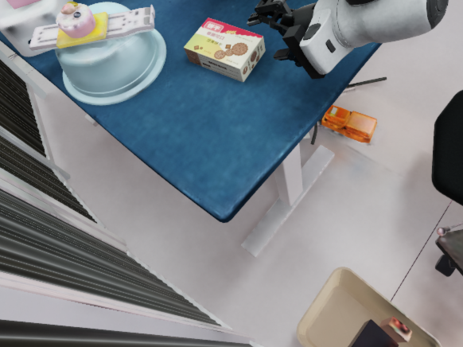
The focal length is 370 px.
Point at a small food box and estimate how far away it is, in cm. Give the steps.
Location: (215, 40)
Endpoints: (192, 36), (258, 61)
Apparent size = sqrt((258 - 192)^2 + (61 - 36)^2) = 71 px
Actual size: about 15.8 cm
Depth = focal length * actual size / apparent size = 370 * 15.8 / 71 = 82.3 cm
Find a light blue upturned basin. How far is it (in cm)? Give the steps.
Location: (118, 76)
Endpoints: (63, 80), (165, 59)
Apparent size = sqrt((165 - 63)^2 + (80 - 59)^2) = 104 px
Actual size: about 24.7 cm
Depth = focal length * actual size / apparent size = 370 * 24.7 / 104 = 87.9 cm
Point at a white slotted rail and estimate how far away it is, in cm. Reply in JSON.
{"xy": [122, 26], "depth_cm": 78.3}
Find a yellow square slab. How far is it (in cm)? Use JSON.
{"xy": [100, 17], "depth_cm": 78.8}
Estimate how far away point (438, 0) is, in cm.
46.3
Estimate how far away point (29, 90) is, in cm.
170.3
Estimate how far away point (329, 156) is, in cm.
145.7
